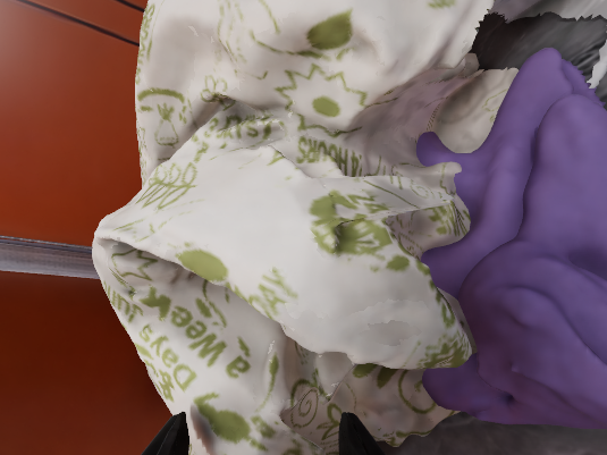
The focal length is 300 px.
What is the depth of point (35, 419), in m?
0.32
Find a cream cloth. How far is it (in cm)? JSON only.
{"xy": [308, 152], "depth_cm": 9.8}
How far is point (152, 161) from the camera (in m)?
0.13
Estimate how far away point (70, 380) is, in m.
0.36
